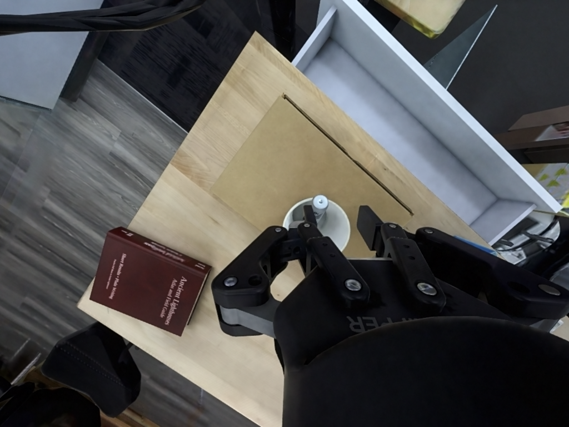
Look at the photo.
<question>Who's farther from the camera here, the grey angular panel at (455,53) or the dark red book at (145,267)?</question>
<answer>Farther: the grey angular panel</answer>
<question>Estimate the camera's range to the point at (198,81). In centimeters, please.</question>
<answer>Approximately 119.4 centimeters.</answer>
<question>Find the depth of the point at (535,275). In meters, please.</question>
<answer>The camera is 0.079 meters from the point at (535,275).</answer>
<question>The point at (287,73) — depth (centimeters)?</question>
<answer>Somewhere near 38.9 centimeters.</answer>
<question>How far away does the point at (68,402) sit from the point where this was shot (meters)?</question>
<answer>Roughly 1.026 meters from the viewpoint.</answer>
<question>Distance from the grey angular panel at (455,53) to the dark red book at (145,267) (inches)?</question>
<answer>Close to 48.6 inches.</answer>
